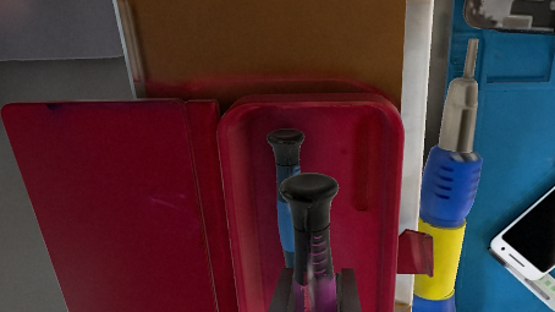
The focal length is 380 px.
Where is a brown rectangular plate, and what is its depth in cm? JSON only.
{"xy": [246, 10], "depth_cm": 16.1}
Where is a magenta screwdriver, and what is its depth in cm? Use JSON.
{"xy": [308, 251], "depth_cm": 11.1}
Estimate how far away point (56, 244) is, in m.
0.19
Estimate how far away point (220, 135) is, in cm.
16.8
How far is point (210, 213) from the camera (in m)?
0.19
